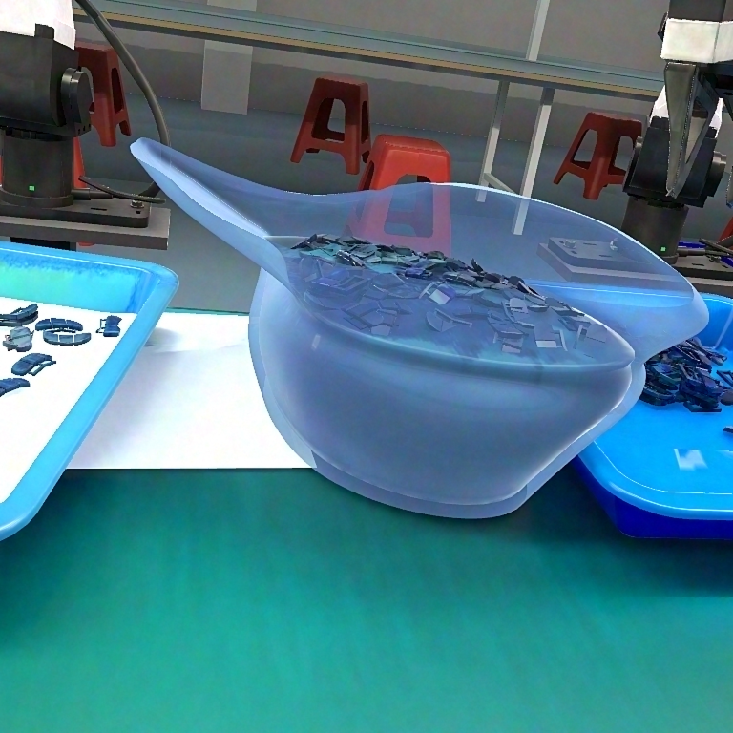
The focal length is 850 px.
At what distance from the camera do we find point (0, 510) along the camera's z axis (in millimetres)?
325

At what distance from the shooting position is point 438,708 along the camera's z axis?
323 millimetres

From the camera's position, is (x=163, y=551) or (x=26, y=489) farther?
(x=163, y=551)

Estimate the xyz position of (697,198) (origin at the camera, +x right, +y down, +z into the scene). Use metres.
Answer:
(0.339, -0.173, 0.873)

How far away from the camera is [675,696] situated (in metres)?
0.35

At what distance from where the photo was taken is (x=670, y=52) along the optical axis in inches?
17.96

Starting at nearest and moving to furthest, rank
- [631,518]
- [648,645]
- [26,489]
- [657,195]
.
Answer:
[26,489] → [648,645] → [631,518] → [657,195]

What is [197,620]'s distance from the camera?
0.35m

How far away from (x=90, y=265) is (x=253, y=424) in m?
0.18

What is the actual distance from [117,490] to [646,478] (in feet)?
0.98

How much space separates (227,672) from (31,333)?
30.0 centimetres

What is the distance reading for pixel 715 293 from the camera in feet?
2.94

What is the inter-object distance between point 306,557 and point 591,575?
0.455 ft

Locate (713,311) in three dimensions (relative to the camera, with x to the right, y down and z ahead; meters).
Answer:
(0.294, -0.046, 0.720)

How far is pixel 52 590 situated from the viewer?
0.35 metres

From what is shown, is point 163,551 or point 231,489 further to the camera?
point 231,489

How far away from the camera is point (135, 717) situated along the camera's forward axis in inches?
11.77
